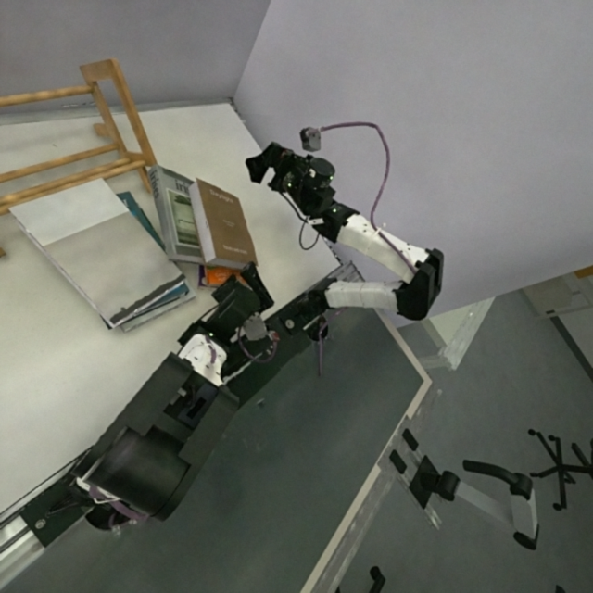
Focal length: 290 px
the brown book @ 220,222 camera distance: 70.2 cm.
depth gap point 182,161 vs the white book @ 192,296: 15.3 cm.
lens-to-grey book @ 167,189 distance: 64.9 cm.
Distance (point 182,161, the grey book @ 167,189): 26.9 cm.
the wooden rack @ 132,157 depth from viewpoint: 71.9 cm.
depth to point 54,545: 48.5 cm.
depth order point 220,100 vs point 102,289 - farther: Point 220,100.
